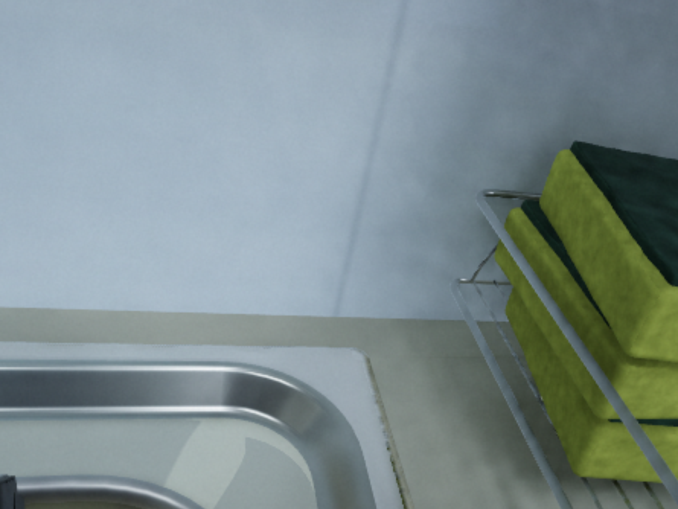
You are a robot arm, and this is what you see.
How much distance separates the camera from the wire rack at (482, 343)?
29.0 centimeters.
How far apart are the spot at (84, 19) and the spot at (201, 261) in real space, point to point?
10.7 centimeters.
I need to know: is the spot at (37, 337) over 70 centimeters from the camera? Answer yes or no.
No.
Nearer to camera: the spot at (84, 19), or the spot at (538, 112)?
The spot at (84, 19).
